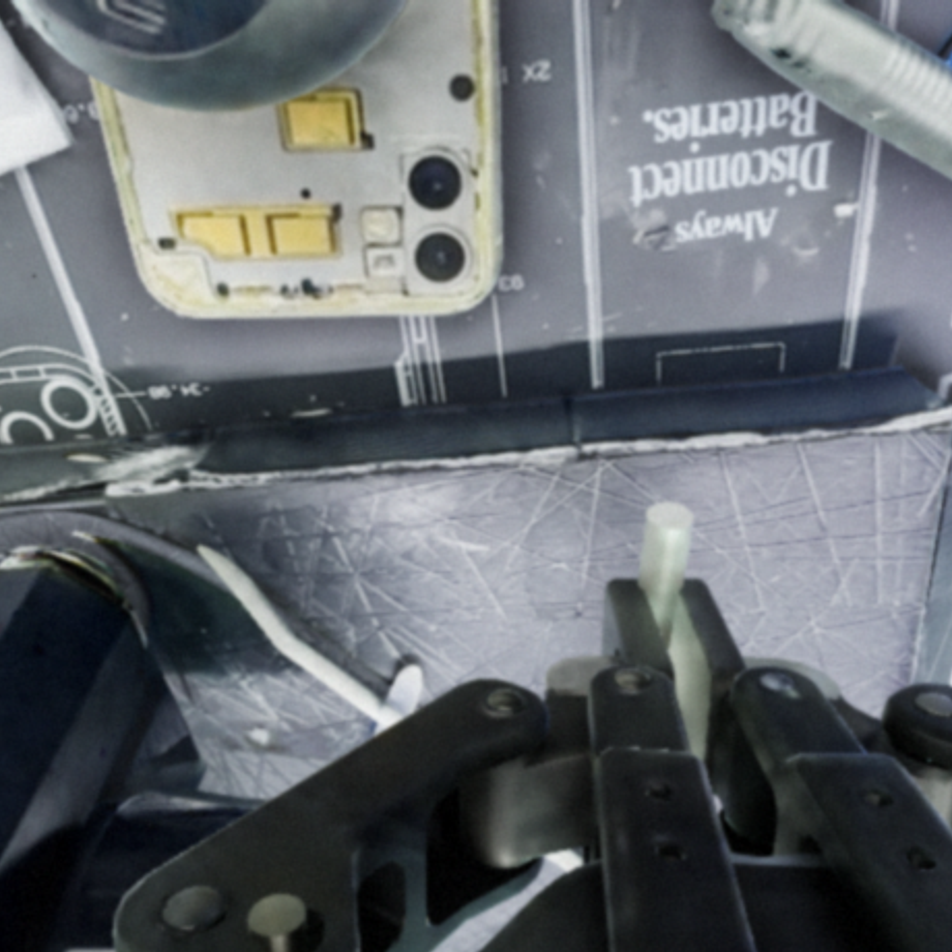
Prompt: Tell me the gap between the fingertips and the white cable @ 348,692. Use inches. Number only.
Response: 3.1

